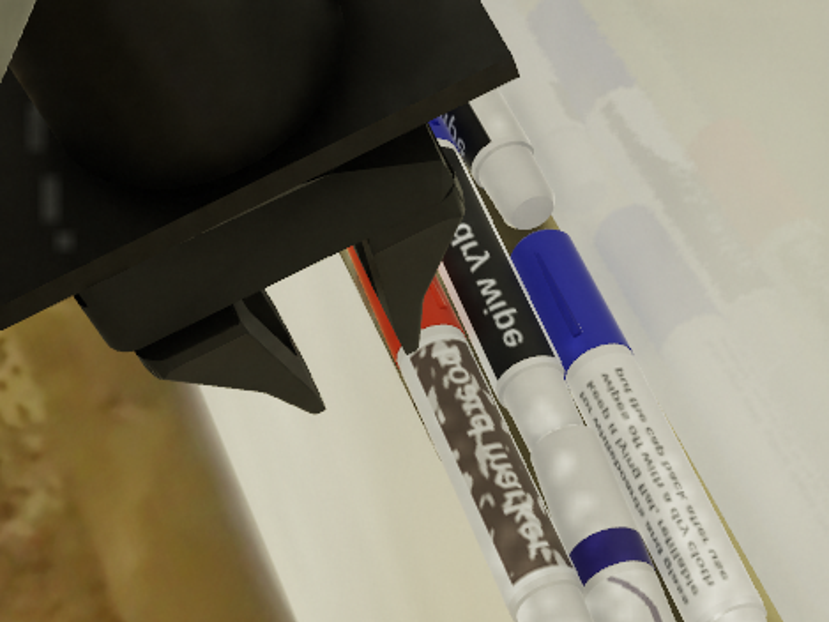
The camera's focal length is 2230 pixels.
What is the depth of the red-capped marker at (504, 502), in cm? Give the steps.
True size ~ 1.7 cm
Endpoints: (468, 520), (536, 488)
Apparent size = sqrt((536 - 468)**2 + (520 - 488)**2) = 75 px
Distance from the camera = focal length * true size / apparent size = 2230 * 1.7 / 75 = 50.5 cm
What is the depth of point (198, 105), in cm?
37.6
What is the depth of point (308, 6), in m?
0.384
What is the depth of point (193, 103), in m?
0.375
